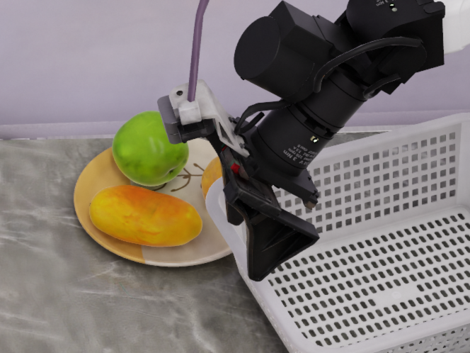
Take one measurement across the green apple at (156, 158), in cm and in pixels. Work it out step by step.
True span ≈ 8.0 cm
Opposite edges: (123, 123), (174, 177)
Span in pixels = √((174 - 123)² + (177 - 123)²) = 74 px
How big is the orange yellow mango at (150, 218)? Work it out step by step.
True span ≈ 11.9 cm
Opposite edges: (89, 203), (200, 231)
Span in pixels = √((200 - 89)² + (231 - 203)²) = 114 px
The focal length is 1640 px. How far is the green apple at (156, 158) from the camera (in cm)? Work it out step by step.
Depth = focal length × true span / span in pixels = 1640 × 8.0 / 74 = 177.3 cm
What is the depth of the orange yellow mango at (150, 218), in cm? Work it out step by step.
Depth = focal length × true span / span in pixels = 1640 × 11.9 / 114 = 171.2 cm
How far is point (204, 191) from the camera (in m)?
1.751
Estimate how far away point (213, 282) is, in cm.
170.2
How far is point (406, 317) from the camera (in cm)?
167.0
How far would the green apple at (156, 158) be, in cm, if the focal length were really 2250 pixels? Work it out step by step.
Depth = focal length × true span / span in pixels = 2250 × 8.0 / 74 = 243.2 cm
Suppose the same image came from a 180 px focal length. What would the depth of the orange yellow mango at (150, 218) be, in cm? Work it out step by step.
Depth = focal length × true span / span in pixels = 180 × 11.9 / 114 = 18.8 cm
